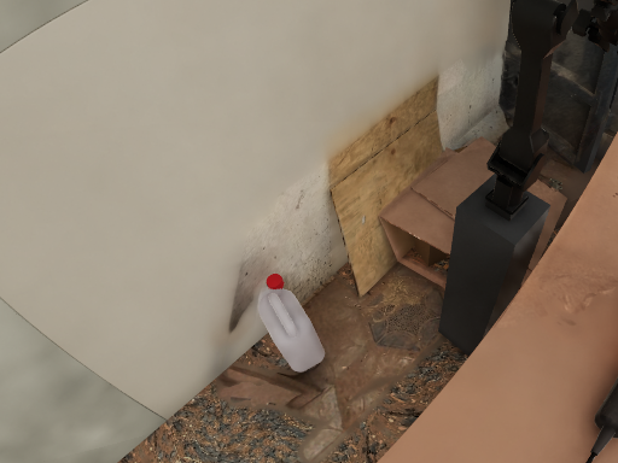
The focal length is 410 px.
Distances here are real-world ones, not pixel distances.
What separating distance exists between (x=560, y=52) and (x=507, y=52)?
0.993 ft

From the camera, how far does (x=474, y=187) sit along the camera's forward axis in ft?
4.192

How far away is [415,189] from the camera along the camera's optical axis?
1295 millimetres

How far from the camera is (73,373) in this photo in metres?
0.799

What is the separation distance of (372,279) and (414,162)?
399 mm

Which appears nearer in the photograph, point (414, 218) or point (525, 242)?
point (525, 242)

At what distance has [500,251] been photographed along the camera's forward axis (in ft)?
2.384

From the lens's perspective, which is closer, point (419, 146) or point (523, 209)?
point (523, 209)

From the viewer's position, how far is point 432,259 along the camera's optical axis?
51.03 inches

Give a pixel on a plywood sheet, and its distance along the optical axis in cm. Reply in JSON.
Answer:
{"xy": [389, 179], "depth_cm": 123.6}

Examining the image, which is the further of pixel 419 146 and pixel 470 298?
pixel 419 146

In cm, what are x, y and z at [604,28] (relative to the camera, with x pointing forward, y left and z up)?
(60.1, -57.2, 40.8)

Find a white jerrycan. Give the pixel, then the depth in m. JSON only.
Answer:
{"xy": [291, 338], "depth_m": 1.014}

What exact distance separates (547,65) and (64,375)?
1.098 metres

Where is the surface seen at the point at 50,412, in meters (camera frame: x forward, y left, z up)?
(0.791, 0.624, -0.424)

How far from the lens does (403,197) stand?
128.8 centimetres

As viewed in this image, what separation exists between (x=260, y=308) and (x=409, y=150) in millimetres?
664

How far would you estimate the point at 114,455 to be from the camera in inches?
40.18

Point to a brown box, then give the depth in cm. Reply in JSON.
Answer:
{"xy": [418, 224], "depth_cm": 121.2}

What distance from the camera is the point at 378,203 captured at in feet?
4.044
